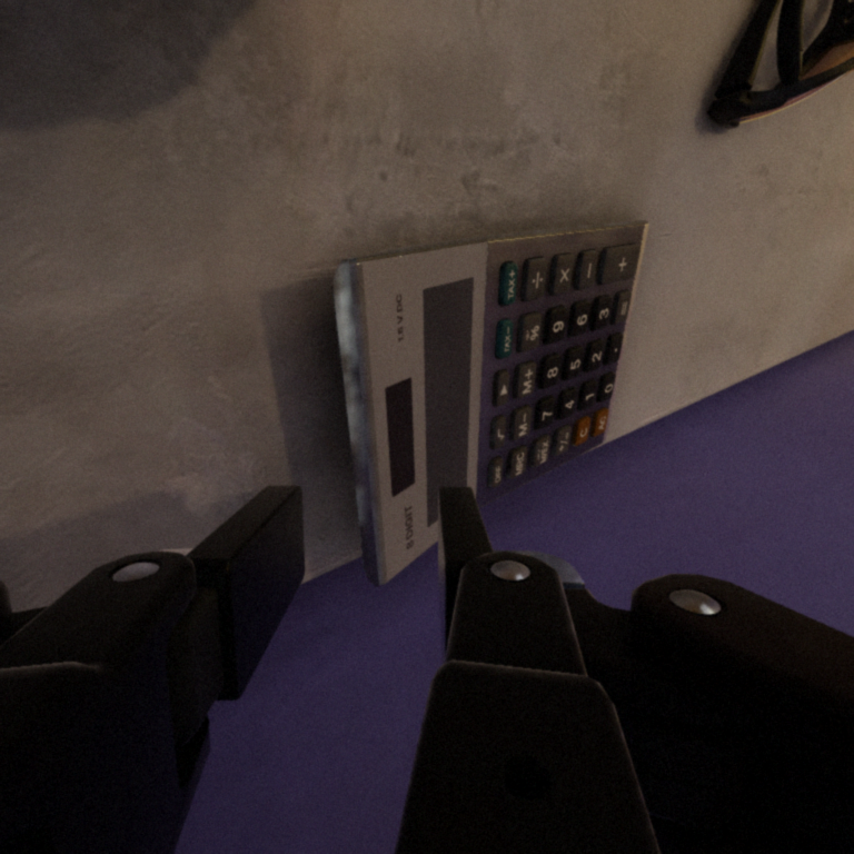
Along the direction of approach, how far does the black sunglasses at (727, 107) lie ahead of the tips?
~100 millimeters
From fingertips to the grey calculator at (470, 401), what's the distance?
~66 millimeters
fingertips to the point at (415, 550), full move in tool frame pls
Right by 8 millimeters, down by 28 millimeters and forward by 49 millimeters
Suppose you drive the end effector forward by 80 millimeters. Would you still come up short of the point at (665, 455)?
Yep
From the tips of the fingers, how far forward along the approach axis is the point at (781, 204)?
~175 millimeters
Before approaching the black sunglasses, how far must I move horizontally and vertically to be lined up?
Right by 130 millimeters and up by 133 millimeters
am i left of the point at (665, 455)
Yep
Lateral shift needed to align the end effector with the point at (781, 204)?
Right by 210 millimeters
